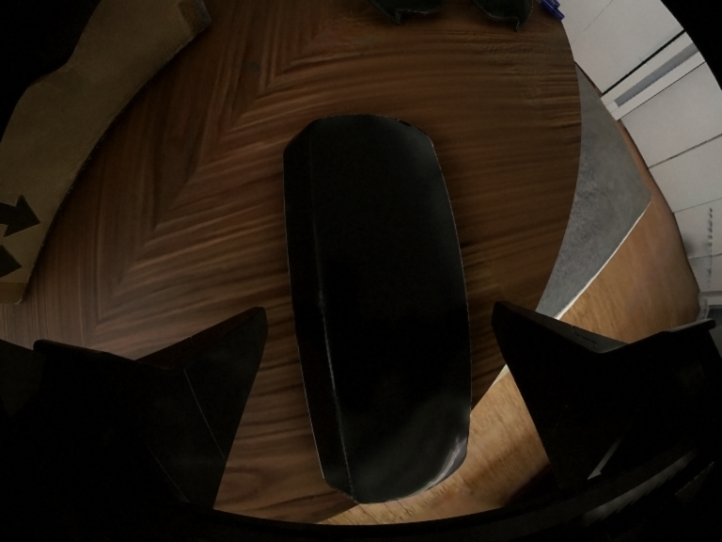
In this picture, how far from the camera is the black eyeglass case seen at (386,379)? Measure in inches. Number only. 3.9
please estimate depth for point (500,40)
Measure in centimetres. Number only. 14.9
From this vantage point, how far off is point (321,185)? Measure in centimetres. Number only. 10.1
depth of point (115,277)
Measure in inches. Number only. 4.8
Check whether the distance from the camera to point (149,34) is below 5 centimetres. no
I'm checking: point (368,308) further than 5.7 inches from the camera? no
